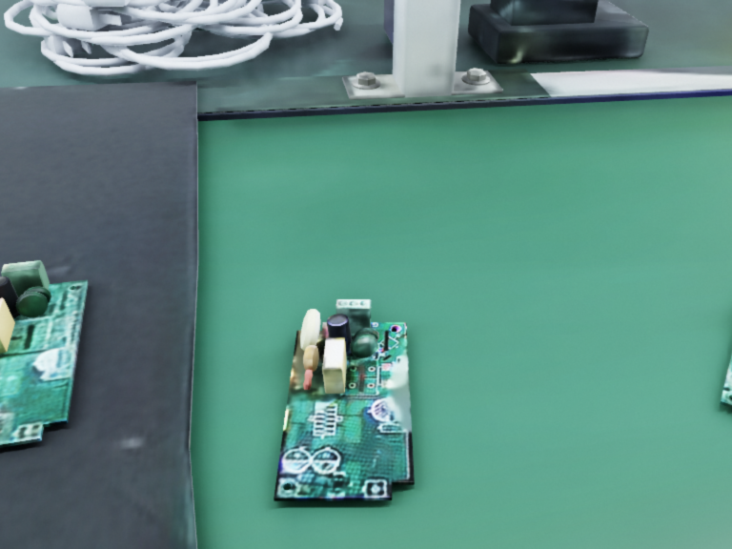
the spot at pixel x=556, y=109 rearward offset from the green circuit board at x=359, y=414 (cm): 23
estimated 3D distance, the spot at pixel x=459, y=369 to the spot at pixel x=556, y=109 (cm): 28
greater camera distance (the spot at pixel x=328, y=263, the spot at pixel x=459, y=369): spot at pixel x=328, y=263
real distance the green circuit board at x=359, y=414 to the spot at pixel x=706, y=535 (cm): 12
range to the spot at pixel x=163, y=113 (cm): 45
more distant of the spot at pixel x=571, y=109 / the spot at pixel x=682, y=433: spot at pixel x=571, y=109
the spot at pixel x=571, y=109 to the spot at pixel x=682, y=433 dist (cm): 30
